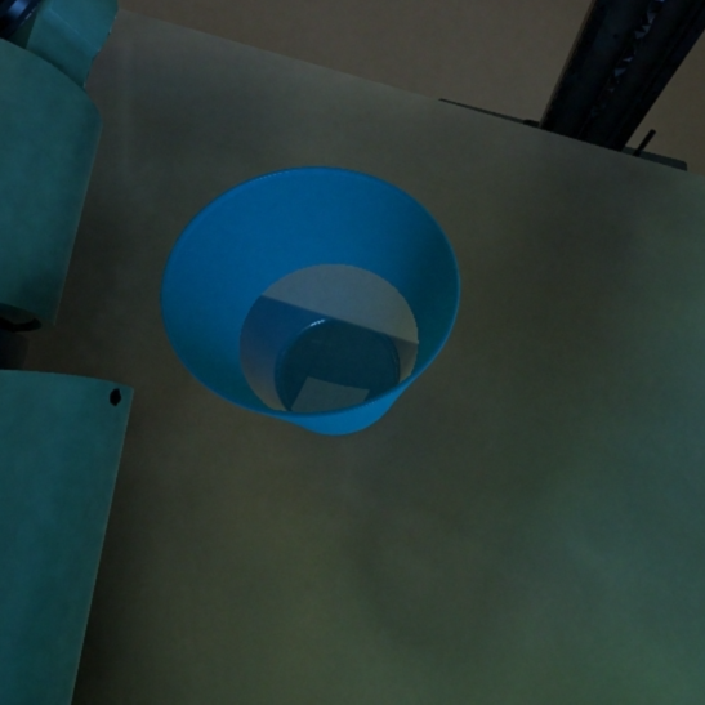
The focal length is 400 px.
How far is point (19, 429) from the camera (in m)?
0.094
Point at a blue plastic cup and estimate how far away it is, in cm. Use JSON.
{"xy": [300, 312], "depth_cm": 14.8}
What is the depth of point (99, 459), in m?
0.110
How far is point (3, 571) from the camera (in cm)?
8.8
